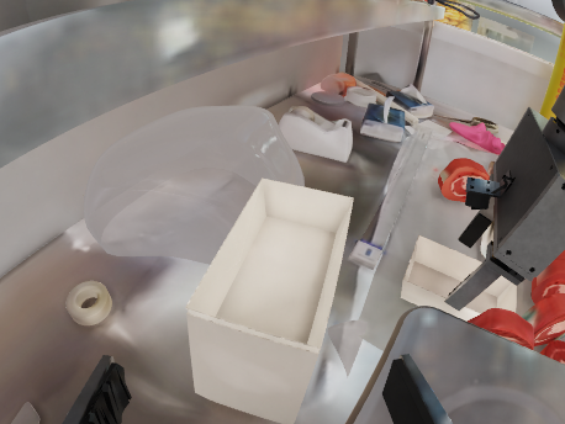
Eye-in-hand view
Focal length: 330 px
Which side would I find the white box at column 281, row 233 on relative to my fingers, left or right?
right

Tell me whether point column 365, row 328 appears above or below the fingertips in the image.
above

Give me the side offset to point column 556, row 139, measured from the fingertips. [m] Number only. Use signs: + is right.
0.238

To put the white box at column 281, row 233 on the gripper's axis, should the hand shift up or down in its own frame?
down

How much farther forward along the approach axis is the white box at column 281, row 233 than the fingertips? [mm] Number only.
189

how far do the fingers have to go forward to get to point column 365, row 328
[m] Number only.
0.185

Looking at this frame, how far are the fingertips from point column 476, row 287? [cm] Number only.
25.3

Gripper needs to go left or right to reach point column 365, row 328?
right

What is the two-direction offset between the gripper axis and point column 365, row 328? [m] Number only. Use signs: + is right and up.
(0.116, -0.122)

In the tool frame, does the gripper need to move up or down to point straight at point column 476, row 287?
down

